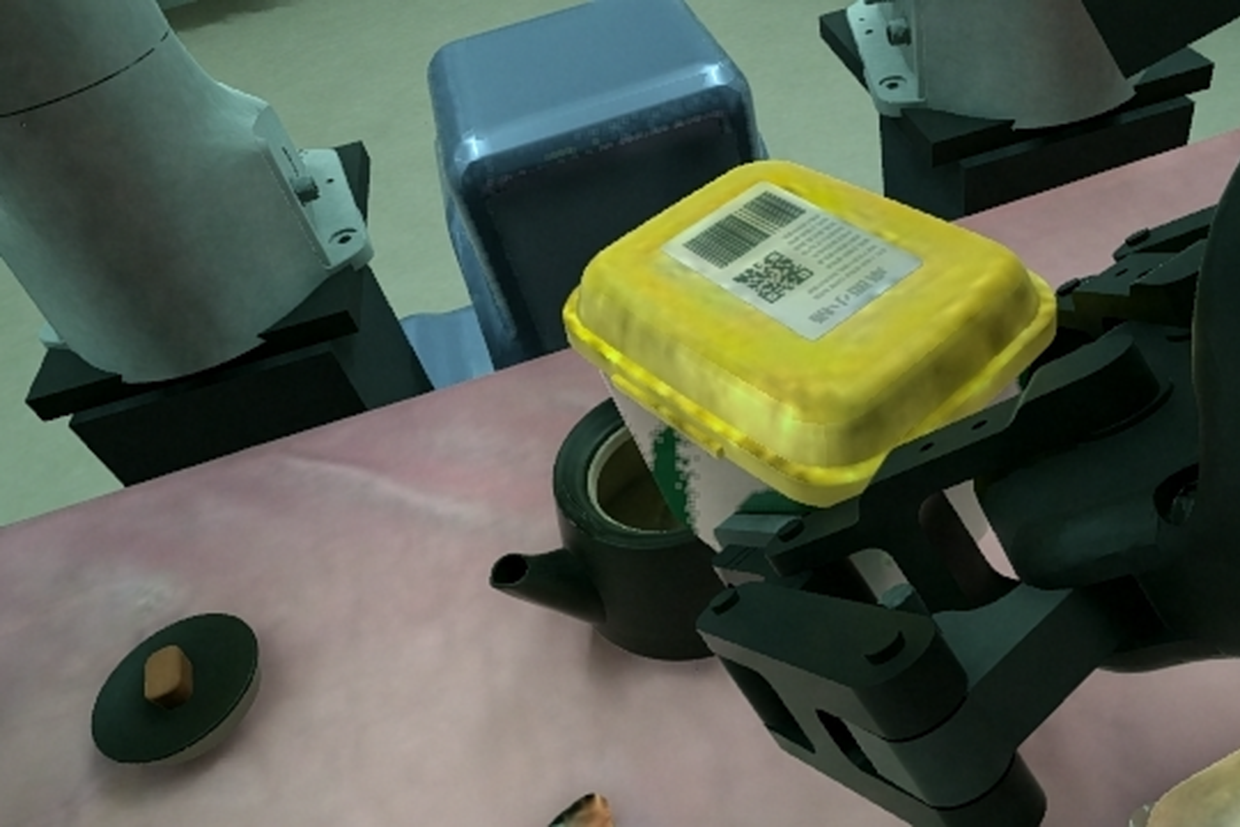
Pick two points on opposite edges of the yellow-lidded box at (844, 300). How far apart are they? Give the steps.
Physical size ≈ 8.4 cm
Opposite edges: (631, 431), (964, 228)
Apparent size = √((964 - 631)² + (431 - 228)²) = 390 px
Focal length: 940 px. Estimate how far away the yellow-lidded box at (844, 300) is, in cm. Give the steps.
Depth = focal length · physical size / apparent size = 940 · 8.4 / 390 = 20.2 cm
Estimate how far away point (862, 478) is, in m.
0.158
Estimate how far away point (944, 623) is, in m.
0.118
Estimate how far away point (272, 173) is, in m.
0.490
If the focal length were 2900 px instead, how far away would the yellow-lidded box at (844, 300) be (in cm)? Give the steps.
Depth = focal length · physical size / apparent size = 2900 · 8.4 / 390 = 62.5 cm
